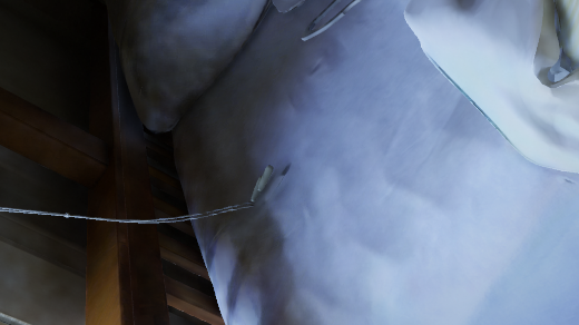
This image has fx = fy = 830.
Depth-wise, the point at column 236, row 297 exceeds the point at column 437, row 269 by 19.4 cm.
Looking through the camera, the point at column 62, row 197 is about 119.0 cm away.
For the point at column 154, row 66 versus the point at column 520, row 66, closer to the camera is the point at column 520, row 66.
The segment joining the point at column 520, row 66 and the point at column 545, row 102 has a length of 3.1 cm.
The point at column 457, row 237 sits 62.0 cm from the camera.
